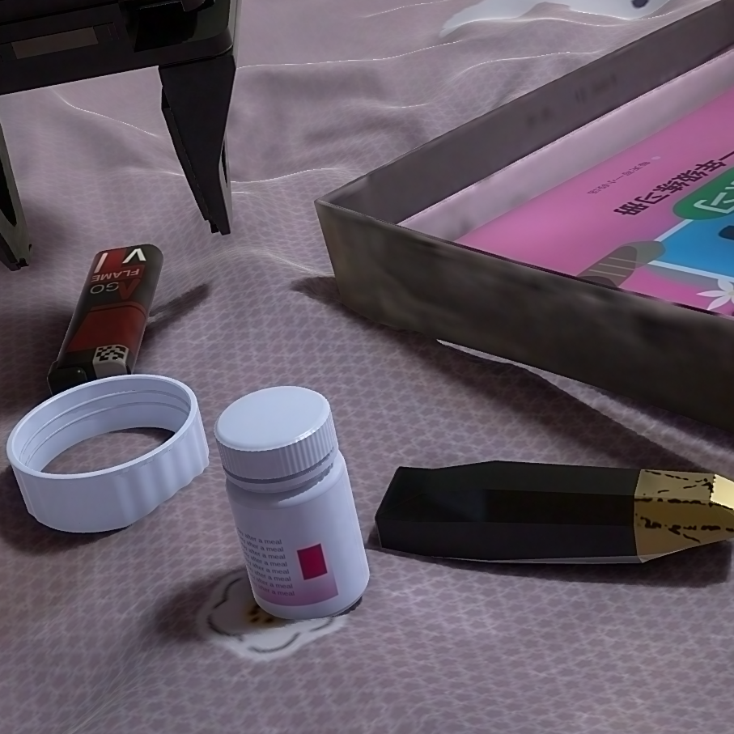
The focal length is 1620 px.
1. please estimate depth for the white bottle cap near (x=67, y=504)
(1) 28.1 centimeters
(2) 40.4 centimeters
2
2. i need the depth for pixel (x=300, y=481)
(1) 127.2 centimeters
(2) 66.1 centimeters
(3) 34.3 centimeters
3
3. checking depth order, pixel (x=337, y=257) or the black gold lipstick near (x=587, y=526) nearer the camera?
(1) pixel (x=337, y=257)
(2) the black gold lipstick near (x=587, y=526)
2
